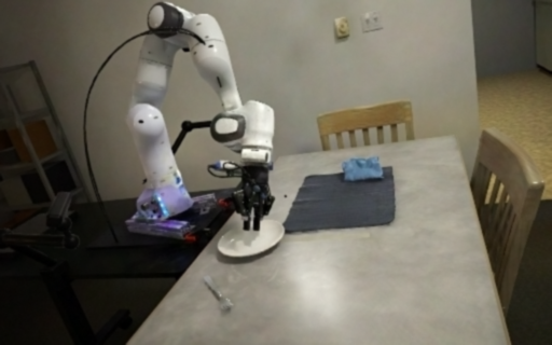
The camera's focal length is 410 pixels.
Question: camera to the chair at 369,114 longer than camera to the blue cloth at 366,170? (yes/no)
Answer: yes

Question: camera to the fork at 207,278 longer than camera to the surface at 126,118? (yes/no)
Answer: no

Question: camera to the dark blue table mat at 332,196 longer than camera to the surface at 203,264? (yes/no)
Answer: yes

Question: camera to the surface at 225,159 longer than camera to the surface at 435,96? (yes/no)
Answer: yes

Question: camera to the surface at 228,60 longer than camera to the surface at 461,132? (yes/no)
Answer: no

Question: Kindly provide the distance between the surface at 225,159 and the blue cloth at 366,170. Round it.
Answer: 171 cm

